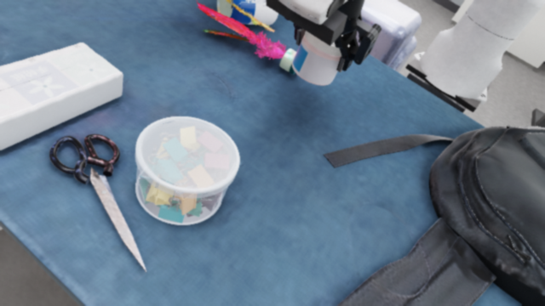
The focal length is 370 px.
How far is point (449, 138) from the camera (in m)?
0.665
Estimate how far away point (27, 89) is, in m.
0.387
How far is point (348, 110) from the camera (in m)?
0.633
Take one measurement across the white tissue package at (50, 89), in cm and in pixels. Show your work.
Real size ≈ 8.3 cm
Opposite edges: (36, 56), (65, 121)
Size in the image = √((65 − 36)² + (121 − 56)²) = 71 px
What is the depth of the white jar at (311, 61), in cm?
56.7
